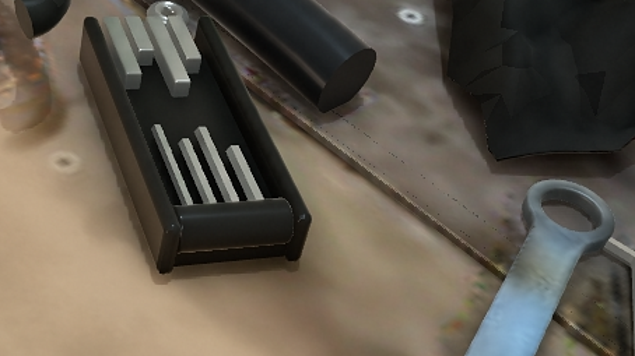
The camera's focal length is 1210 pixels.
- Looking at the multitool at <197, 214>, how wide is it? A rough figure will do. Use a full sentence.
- To fit around the multitool at <197, 214>, the fingers should spread 4 centimetres.
